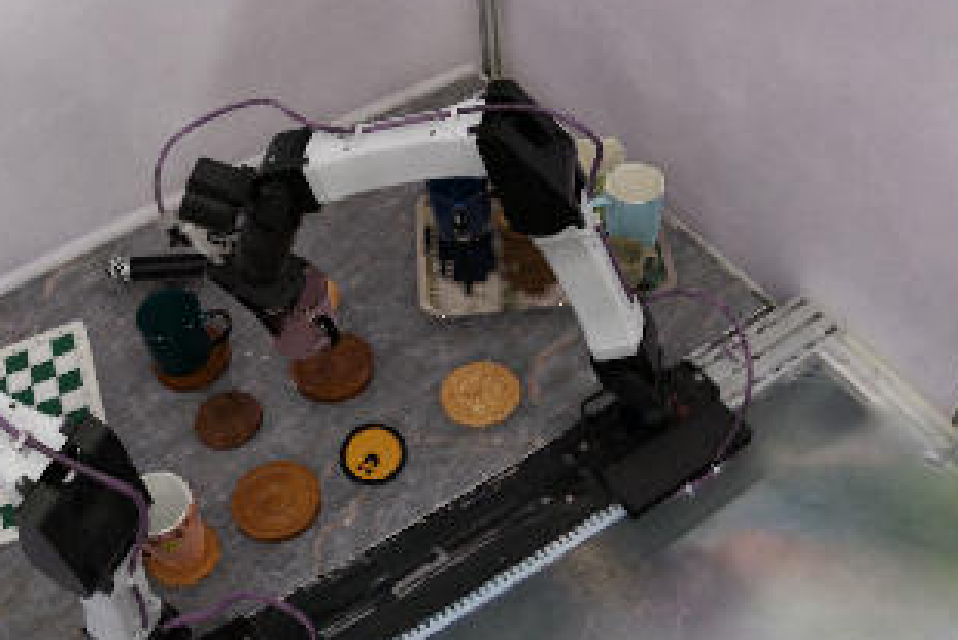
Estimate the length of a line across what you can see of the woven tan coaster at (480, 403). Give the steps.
True span ≈ 10.0 cm
Opposite edges: (445, 411), (515, 376)
Span in pixels = √((515 − 445)² + (411 − 376)²) = 78 px
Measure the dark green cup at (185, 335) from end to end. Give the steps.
True span ≈ 11.3 cm
Opposite edges: (142, 302), (210, 354)
Span in pixels = √((210 − 142)² + (354 − 302)²) = 86 px
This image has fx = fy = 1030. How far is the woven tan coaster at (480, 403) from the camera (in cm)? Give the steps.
Distance = focal length × true span ÷ span in pixels = 1030 × 10.0 ÷ 78 = 132.1 cm
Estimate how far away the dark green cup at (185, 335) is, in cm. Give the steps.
Distance = focal length × true span ÷ span in pixels = 1030 × 11.3 ÷ 86 = 135.3 cm
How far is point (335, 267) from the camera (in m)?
1.444
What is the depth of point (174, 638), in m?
0.943
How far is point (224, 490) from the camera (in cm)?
118.8
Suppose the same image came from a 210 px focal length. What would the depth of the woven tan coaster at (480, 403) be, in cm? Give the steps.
Distance = focal length × true span ÷ span in pixels = 210 × 10.0 ÷ 78 = 26.9 cm
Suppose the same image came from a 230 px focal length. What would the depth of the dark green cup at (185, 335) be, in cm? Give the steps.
Distance = focal length × true span ÷ span in pixels = 230 × 11.3 ÷ 86 = 30.2 cm
